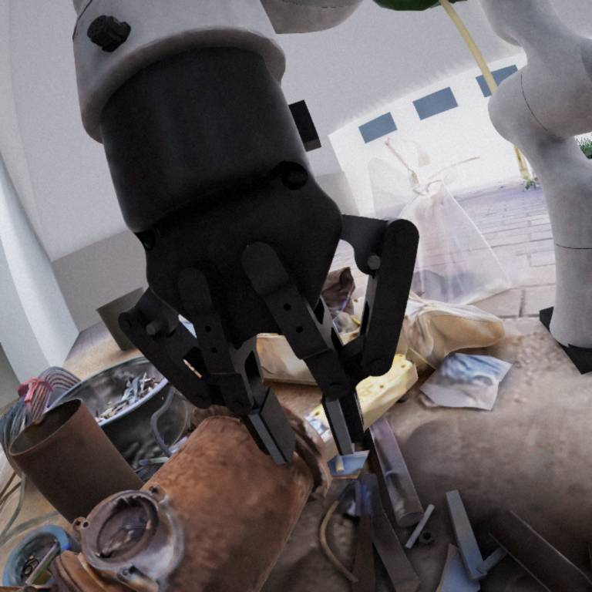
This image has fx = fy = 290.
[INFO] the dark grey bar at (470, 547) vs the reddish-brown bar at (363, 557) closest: The dark grey bar.
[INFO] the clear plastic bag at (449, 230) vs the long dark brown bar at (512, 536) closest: The long dark brown bar.
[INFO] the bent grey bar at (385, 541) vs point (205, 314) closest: Point (205, 314).
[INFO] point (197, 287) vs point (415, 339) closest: Point (197, 287).
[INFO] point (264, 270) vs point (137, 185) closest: Point (137, 185).
